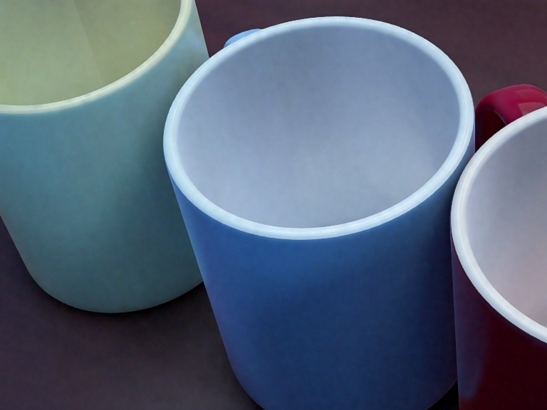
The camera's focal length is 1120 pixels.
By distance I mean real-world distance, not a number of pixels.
From the point at (471, 282), how far is the point at (53, 229)?
The point at (471, 282) and the point at (53, 229) sit about 5.8 inches from each other.
Give me the range from the camera to the point at (310, 318).
From the viewpoint of this photo, the point at (310, 318) is 11.3 inches away.
depth of the point at (179, 172)
The point at (179, 172) appears at a camera distance of 11.1 inches.
